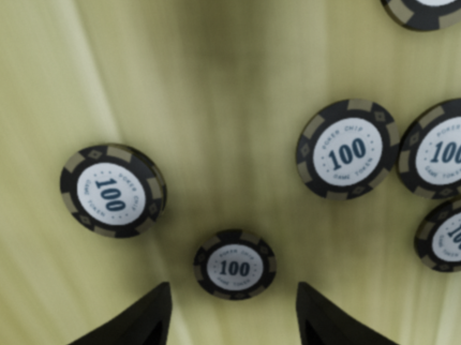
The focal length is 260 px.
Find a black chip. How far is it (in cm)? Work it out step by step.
Position in the image: (220, 267)
Endpoints: (192, 264), (276, 264)
Span in pixels = 276 − 192 = 84 px
Actual span ≈ 4.0 cm
Depth = focal length × actual span ÷ span in pixels = 260 × 4.0 ÷ 84 = 12.4 cm
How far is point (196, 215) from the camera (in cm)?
11.8
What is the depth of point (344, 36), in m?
0.091
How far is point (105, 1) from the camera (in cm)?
8.6
